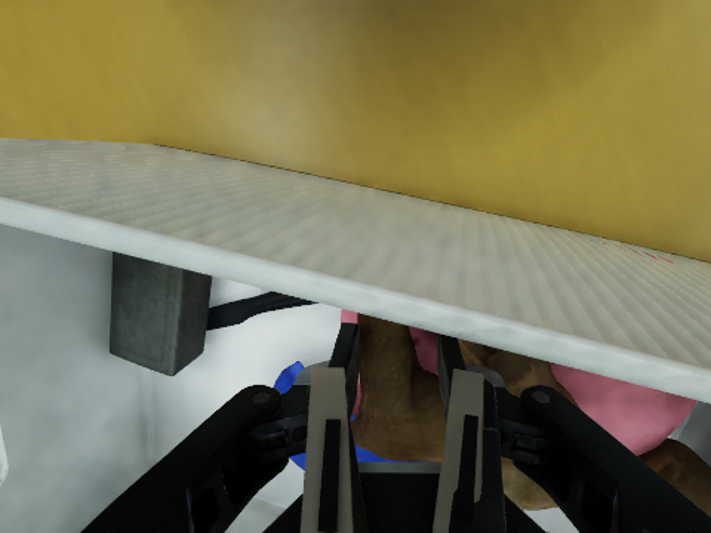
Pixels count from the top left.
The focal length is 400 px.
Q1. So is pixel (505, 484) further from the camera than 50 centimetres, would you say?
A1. no

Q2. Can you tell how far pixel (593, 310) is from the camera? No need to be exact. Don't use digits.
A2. nine centimetres

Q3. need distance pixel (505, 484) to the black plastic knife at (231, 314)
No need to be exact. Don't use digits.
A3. twenty centimetres

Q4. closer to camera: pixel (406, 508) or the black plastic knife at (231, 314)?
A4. pixel (406, 508)

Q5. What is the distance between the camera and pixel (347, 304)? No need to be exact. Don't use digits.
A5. seven centimetres

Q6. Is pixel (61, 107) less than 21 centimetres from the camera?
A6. no

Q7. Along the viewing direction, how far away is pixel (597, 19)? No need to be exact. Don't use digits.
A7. seventeen centimetres

